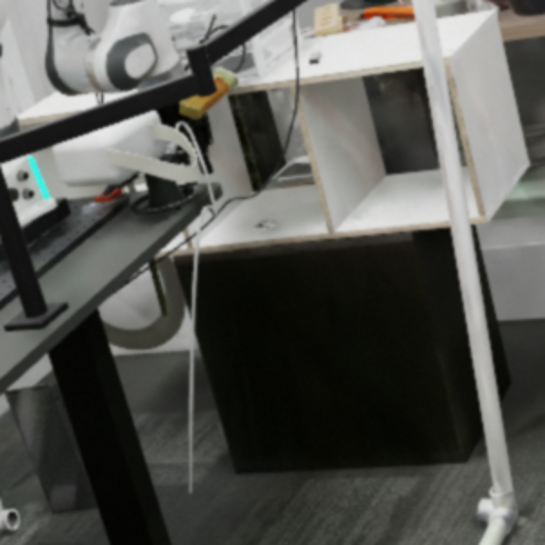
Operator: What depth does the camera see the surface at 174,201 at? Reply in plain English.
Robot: The camera is 2.73 meters from the surface at 174,201.
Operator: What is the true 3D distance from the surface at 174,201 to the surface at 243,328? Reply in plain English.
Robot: Estimated: 0.67 meters.
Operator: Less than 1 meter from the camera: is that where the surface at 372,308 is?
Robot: No.
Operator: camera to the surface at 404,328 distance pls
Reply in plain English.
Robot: That's 3.22 meters.
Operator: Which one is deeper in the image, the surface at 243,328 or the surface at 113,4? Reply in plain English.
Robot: I'd go with the surface at 243,328.
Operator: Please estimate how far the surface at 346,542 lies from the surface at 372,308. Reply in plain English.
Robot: It comes to 0.43 meters.
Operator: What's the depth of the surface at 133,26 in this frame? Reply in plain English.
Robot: Roughly 2.85 meters from the viewpoint.
